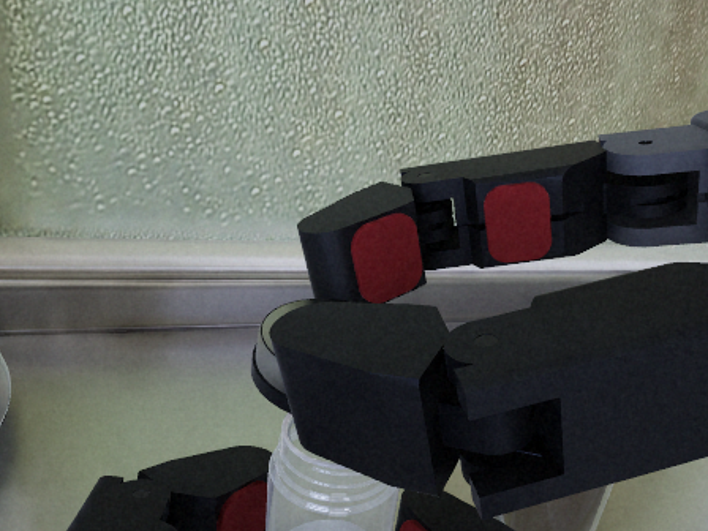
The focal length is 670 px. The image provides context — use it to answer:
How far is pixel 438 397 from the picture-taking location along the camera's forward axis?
0.17 meters

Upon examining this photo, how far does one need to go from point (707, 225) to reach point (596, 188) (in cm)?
4.8

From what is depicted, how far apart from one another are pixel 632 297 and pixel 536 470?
0.05 m

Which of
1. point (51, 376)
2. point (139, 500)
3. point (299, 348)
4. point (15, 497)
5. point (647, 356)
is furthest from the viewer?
point (51, 376)

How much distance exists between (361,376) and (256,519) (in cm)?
14.6

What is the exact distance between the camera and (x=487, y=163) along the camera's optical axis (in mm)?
291

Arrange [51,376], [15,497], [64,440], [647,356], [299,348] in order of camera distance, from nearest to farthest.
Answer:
[647,356] → [299,348] → [15,497] → [64,440] → [51,376]

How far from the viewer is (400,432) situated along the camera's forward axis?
166mm

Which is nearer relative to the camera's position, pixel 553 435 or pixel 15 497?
pixel 553 435

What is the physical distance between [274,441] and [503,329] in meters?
0.26

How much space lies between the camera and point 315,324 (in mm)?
190

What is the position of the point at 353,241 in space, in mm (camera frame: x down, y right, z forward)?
(-9, 0, 258)

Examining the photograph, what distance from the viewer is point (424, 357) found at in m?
0.16

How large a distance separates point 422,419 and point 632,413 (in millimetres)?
51

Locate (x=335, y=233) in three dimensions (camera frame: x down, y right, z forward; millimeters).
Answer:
(-12, -7, 255)

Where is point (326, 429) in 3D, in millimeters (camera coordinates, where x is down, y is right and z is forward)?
(46, -8, 186)

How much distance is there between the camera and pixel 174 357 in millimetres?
457

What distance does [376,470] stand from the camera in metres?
0.18

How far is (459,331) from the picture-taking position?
169 mm

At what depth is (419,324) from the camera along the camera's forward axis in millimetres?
179

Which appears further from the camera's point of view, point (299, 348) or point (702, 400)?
point (299, 348)

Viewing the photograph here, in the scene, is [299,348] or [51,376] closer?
[299,348]

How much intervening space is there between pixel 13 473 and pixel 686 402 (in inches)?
12.83
